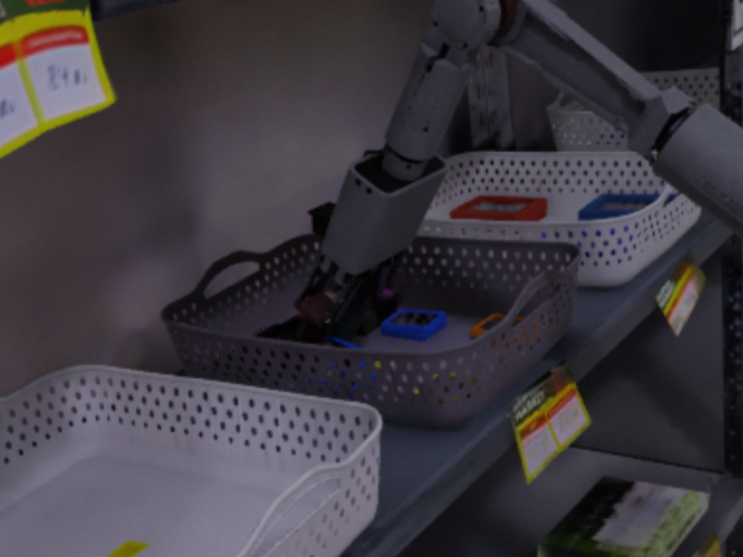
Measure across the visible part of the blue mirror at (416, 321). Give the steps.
Physical size ≈ 5.9 cm
Opposite edges: (383, 321), (443, 321)
Size in pixels = 443 - 383 = 60 px
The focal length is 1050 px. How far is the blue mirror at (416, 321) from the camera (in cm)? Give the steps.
Depth = focal length * physical size / size in pixels = 1050 * 5.9 / 60 = 103.2 cm
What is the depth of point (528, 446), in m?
0.87
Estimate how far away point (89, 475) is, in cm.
86.8
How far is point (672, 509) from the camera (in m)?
1.33
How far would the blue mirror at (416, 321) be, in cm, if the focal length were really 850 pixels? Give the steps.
Depth = focal length * physical size / size in pixels = 850 * 5.9 / 60 = 83.6 cm
